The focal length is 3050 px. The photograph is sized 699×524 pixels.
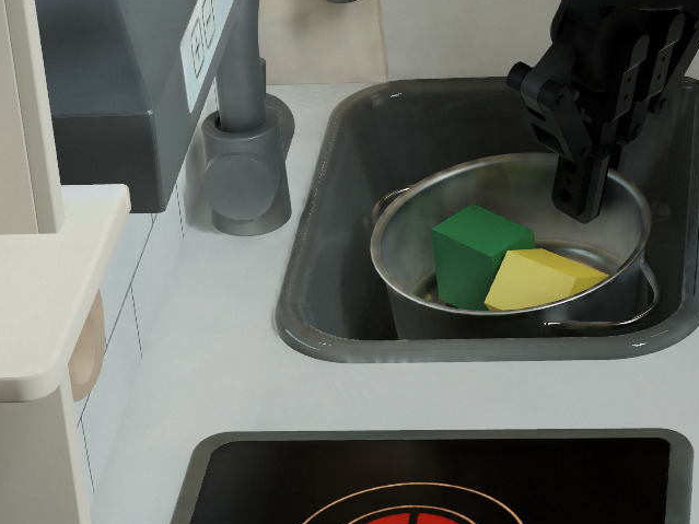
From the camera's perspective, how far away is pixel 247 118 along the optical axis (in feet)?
4.35

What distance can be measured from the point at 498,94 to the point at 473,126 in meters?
0.02

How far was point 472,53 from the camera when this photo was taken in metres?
1.48

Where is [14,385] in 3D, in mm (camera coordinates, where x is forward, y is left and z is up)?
(764, 84, -31)

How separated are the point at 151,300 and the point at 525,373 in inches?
6.58

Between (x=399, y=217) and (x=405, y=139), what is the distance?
0.10m

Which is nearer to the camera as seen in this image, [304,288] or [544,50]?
[304,288]

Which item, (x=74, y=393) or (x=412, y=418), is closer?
(x=74, y=393)

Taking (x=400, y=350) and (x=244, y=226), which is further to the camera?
(x=244, y=226)

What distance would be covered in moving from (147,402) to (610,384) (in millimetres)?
188

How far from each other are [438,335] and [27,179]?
1.633ft

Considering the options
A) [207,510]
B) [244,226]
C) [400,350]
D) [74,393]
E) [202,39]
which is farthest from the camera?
[244,226]

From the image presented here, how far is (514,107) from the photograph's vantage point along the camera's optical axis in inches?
56.50

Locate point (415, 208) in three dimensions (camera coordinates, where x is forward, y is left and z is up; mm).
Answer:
(1357, -29, 24)

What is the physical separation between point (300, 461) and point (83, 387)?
5.19 inches

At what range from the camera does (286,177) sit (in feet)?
4.42

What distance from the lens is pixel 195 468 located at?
1187mm

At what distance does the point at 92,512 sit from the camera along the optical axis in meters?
1.18

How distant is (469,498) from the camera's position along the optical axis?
3.779 ft

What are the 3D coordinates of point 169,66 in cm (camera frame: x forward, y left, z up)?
(85.7, 5.1, 5.5)

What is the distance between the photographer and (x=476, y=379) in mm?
1229

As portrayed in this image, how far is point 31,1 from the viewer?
0.79 m

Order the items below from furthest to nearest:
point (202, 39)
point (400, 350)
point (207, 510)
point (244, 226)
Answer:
point (244, 226) > point (400, 350) > point (207, 510) > point (202, 39)
